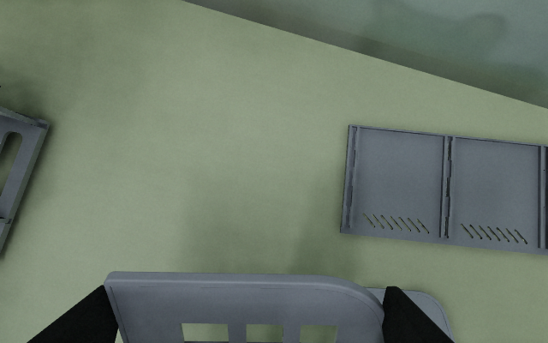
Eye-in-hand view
Query: The spot at pixel (449, 88) — depth?
(A) 19 cm
(B) 31 cm
(C) 7 cm
(D) 11 cm
Result: B
Query: what depth is the spot at pixel (347, 81) at
(A) 17 cm
(B) 31 cm
(C) 56 cm
Result: B
Query: The spot at pixel (227, 39) to the spot at pixel (184, 183), how far?
(A) 7 cm
(B) 13 cm
Result: B
